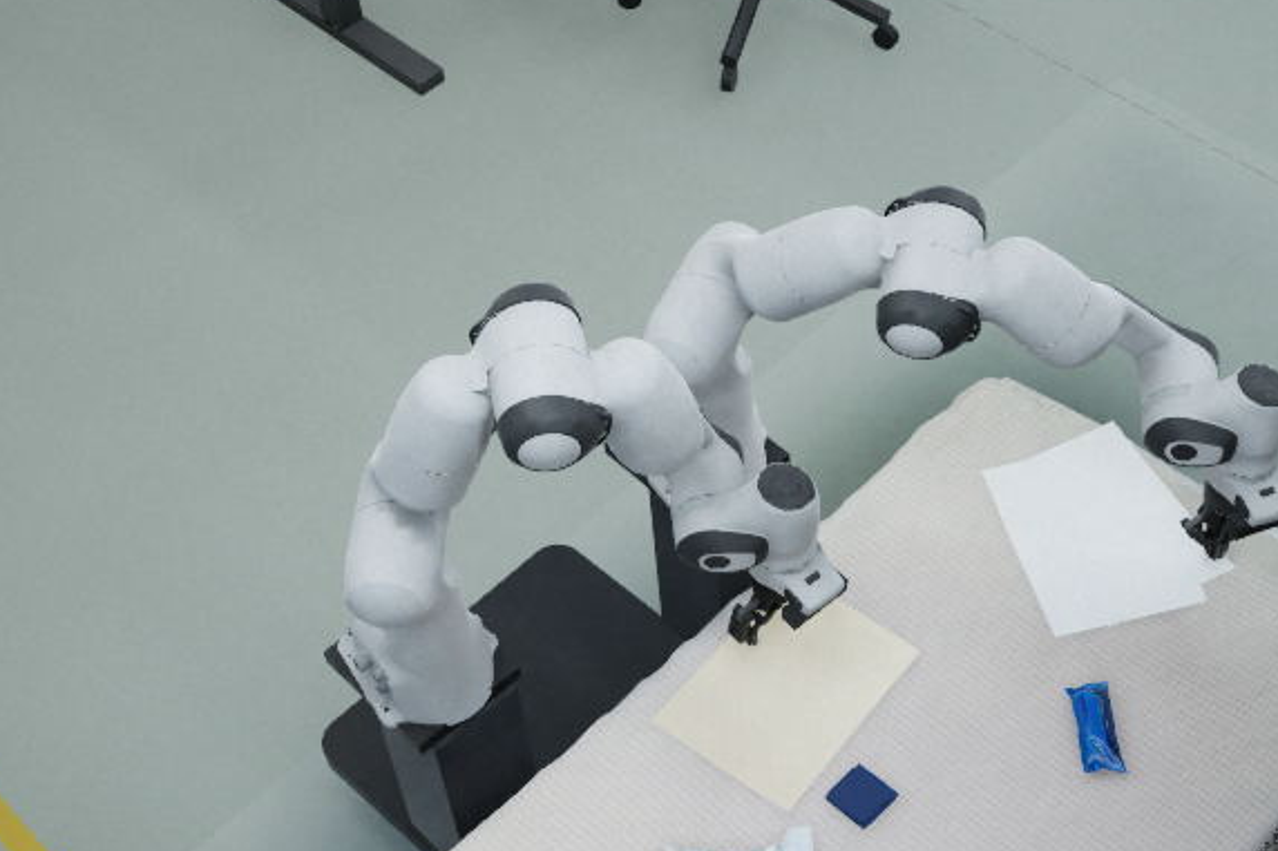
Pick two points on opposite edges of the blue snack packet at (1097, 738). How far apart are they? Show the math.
True span ≈ 11.2 cm
Edge pixels: (1085, 685), (1104, 768)
Span in pixels = sqrt((1104 - 1085)^2 + (768 - 685)^2) = 85 px
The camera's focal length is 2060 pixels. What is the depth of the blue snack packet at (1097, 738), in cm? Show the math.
Depth = focal length * true span / span in pixels = 2060 * 11.2 / 85 = 271.4 cm
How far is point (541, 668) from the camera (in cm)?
340.3
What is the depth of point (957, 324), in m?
2.361
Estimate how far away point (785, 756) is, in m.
2.611
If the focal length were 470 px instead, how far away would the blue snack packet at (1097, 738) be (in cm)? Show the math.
Depth = focal length * true span / span in pixels = 470 * 11.2 / 85 = 61.9 cm
